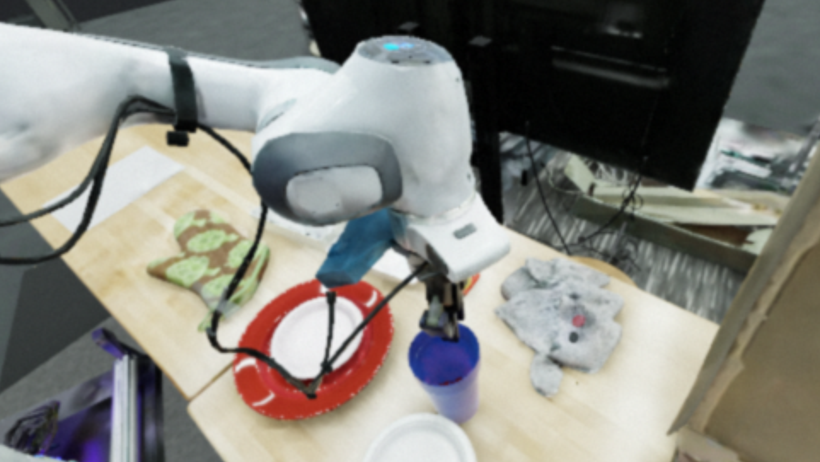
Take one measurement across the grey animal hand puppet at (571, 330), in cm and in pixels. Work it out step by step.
Physical size ≈ 21.8 cm
Edges: (532, 257), (594, 373)
Size in the image = sqrt((594 - 532)^2 + (373 - 257)^2) = 132 px
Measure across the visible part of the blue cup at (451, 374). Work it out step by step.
Physical size ≈ 7.7 cm
Edges: (417, 382), (480, 368)
Size in the image = sqrt((480 - 417)^2 + (382 - 368)^2) = 65 px
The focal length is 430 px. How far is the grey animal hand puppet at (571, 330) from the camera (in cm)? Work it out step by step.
Depth = focal length * physical size / size in the image = 430 * 21.8 / 132 = 71.0 cm
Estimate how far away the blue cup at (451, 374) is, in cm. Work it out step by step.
Depth = focal length * physical size / size in the image = 430 * 7.7 / 65 = 50.9 cm
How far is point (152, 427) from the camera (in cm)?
80.0
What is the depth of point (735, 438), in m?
0.528
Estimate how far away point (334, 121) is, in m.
0.308
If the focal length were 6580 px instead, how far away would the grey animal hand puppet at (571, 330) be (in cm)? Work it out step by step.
Depth = focal length * physical size / size in the image = 6580 * 21.8 / 132 = 1086.7 cm
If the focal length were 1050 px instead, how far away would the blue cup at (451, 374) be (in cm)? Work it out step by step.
Depth = focal length * physical size / size in the image = 1050 * 7.7 / 65 = 124.4 cm
